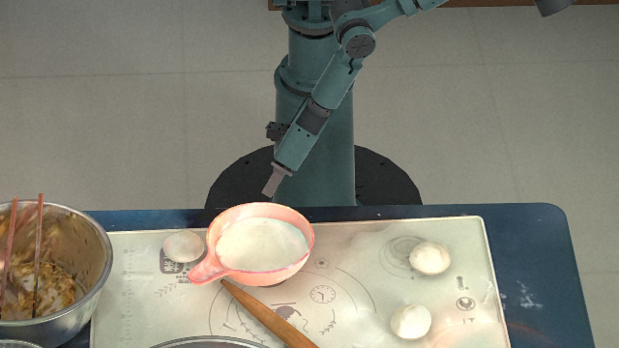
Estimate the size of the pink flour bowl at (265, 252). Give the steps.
Actual size ≈ 16.9 cm
Endpoints: (206, 244), (313, 244)
Size in the image = 313 − 206 = 107 px
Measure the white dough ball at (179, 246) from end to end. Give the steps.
Actual size ≈ 6.5 cm
Endpoints: (163, 246), (204, 246)
Size in the image = 204 − 163 = 41 px
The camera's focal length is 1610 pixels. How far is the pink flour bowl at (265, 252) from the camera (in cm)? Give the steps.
Depth = focal length × actual size / size in the image = 1610 × 16.9 / 107 = 254.3 cm
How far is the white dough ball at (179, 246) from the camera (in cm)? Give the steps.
Depth = focal length × actual size / size in the image = 1610 × 6.5 / 41 = 255.2 cm
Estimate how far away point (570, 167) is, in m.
3.977
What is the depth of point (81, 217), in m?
2.525
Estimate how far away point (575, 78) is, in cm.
424.7
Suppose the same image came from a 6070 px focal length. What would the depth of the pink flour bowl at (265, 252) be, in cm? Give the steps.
Depth = focal length × actual size / size in the image = 6070 × 16.9 / 107 = 958.7 cm
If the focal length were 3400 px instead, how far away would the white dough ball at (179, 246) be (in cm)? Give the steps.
Depth = focal length × actual size / size in the image = 3400 × 6.5 / 41 = 539.0 cm
